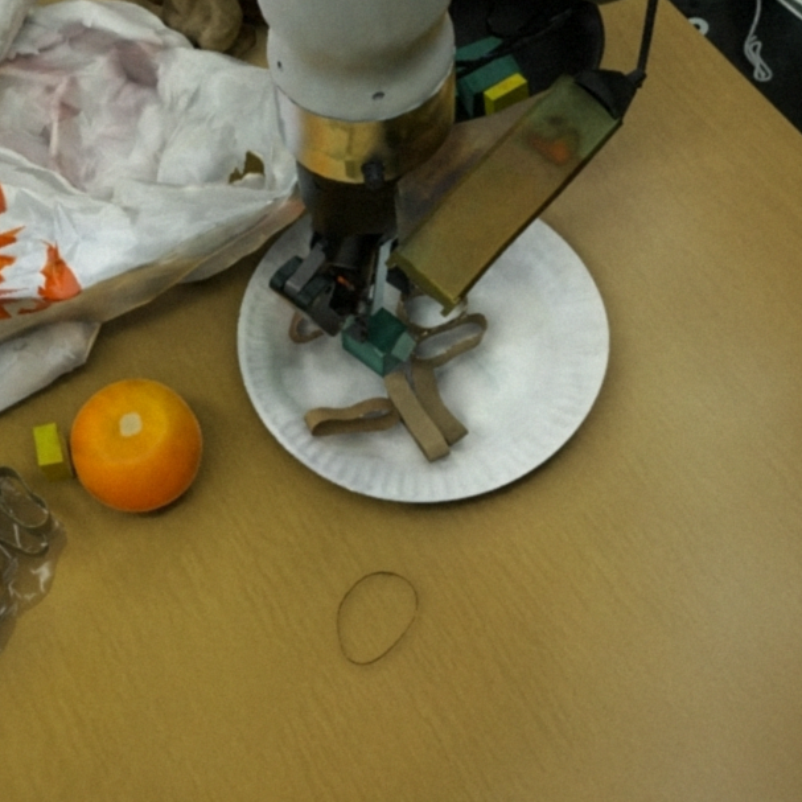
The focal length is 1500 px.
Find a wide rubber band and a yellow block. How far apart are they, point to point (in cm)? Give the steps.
Wide rubber band: at (394, 381), depth ~ 89.5 cm
Yellow block: at (52, 455), depth ~ 88.4 cm
Offset in the image plane ~ 20.7 cm
Depth offset = 89.5 - 88.4 = 1.1 cm
Total distance = sqrt(offset in the image plane**2 + depth offset**2) = sqrt(20.7**2 + 1.1**2) = 20.7 cm
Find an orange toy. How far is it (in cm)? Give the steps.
Position in the image: (147, 427)
Opposite edges: (136, 379), (136, 511)
Size in the image = 511 - 379 = 132 px
True size ~ 7.6 cm
Distance = focal length * true size / size in the image = 1500 * 7.6 / 132 = 86.4 cm
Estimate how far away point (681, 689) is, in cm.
81.1
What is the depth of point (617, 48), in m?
1.04
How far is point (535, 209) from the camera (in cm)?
70.7
